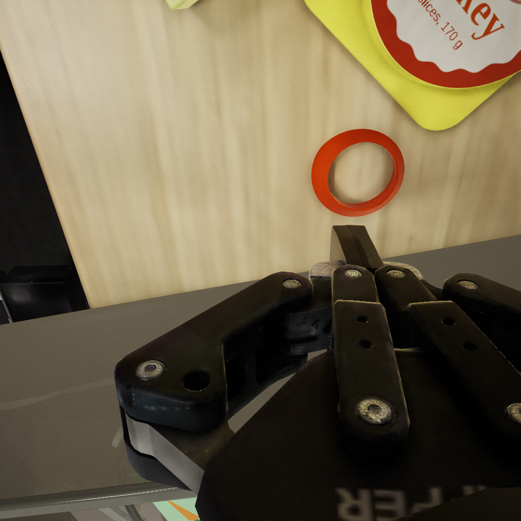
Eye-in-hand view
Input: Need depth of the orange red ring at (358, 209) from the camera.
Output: about 213 mm
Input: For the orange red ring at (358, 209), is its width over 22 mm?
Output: yes
